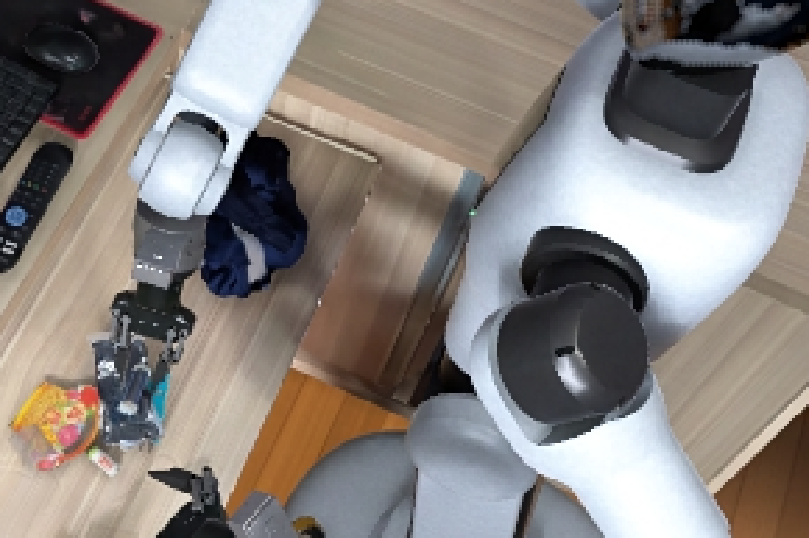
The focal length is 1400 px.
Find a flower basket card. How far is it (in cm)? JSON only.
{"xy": [79, 402], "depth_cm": 161.4}
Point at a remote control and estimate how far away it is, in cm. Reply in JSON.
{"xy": [12, 218], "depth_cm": 162.0}
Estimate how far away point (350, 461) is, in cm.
215.6
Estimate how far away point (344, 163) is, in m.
1.85
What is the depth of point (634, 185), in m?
1.08
